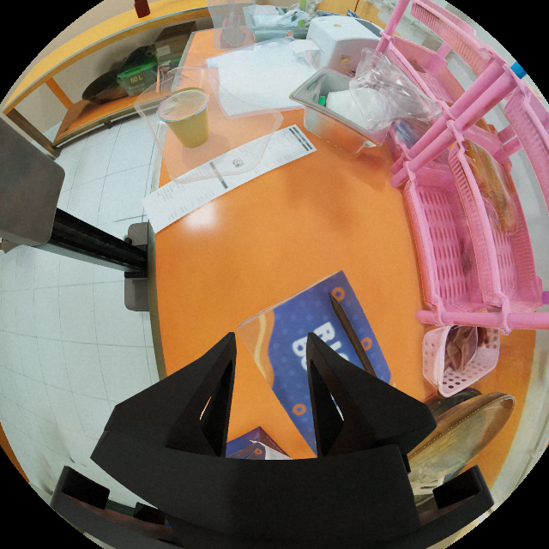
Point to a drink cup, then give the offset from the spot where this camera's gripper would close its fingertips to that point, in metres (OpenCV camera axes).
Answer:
(193,105), offset (-0.129, -0.310, 0.156)

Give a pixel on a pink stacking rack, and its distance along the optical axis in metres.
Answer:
[461,272], 0.370 metres

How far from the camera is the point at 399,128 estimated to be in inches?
13.89

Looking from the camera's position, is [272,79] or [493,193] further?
[272,79]

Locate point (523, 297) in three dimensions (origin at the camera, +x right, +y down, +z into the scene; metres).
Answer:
(0.438, 0.040, 0.211)

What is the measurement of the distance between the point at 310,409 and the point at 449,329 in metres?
0.282

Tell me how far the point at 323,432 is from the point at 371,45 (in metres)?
0.660

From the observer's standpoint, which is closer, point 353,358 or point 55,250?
point 353,358

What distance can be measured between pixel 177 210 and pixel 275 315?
0.274 m

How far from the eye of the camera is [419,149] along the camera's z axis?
0.978 ft

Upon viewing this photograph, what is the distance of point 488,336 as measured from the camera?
1.044ft

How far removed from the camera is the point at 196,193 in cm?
35.4

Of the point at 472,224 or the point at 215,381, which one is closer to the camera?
the point at 215,381

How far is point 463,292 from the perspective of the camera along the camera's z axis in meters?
0.365

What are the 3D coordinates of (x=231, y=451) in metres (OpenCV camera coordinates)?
(-0.072, 0.296, 0.284)

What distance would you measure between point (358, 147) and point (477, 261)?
28.7 cm

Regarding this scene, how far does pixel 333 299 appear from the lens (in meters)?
0.184

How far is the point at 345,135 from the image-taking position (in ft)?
1.096

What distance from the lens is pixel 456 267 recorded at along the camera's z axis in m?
0.370
